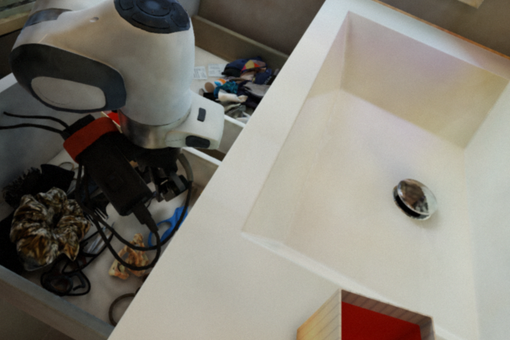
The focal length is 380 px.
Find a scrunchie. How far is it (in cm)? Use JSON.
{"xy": [29, 238], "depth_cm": 48.0}
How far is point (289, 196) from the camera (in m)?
0.482
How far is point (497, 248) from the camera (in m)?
0.516
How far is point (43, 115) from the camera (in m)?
0.571
